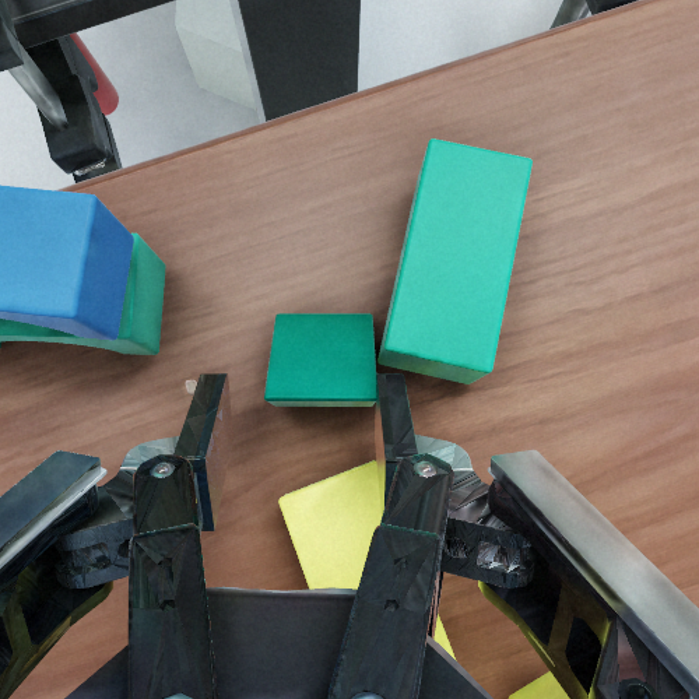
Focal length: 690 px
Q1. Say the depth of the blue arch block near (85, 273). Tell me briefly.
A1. The distance from the camera to the blue arch block near (85, 273) is 149 mm.

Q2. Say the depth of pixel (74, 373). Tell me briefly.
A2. The distance from the camera to pixel (74, 373) is 204 mm.

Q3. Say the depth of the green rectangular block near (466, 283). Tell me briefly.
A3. The distance from the camera to the green rectangular block near (466, 283) is 179 mm.

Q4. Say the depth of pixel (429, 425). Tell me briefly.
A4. The distance from the camera to pixel (429, 425) is 202 mm.

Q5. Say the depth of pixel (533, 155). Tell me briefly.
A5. The distance from the camera to pixel (533, 155) is 216 mm.

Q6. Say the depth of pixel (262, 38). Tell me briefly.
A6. The distance from the camera to pixel (262, 38) is 448 mm.

